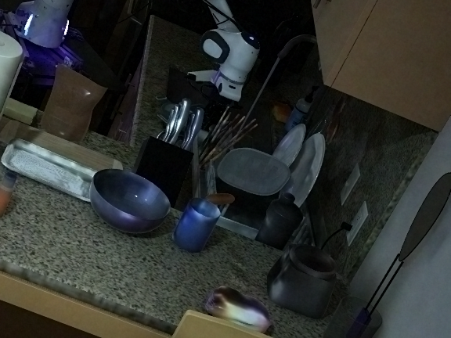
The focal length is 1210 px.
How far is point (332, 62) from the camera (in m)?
2.936
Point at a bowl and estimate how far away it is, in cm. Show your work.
Location: (141, 199)
Opposite edges: (90, 183), (164, 220)
Size in the image = sqrt((164 - 90)^2 + (220 - 183)^2) = 83 px
True size: about 19.9 cm
Depth = focal length * true size / size in the image = 1210 * 19.9 / 83 = 290.1 cm
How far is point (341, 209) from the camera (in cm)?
345.8
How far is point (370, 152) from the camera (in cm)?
340.0
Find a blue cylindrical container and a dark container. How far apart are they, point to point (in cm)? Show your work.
Blue cylindrical container: pixel (198, 234), depth: about 296.5 cm
Dark container: pixel (283, 214), depth: about 314.8 cm
Difference in the image plane: about 23.1 cm
Depth difference = 314.8 - 296.5 = 18.3 cm
Total distance = sqrt(difference in the image plane^2 + depth difference^2) = sqrt(23.1^2 + 18.3^2) = 29.5 cm
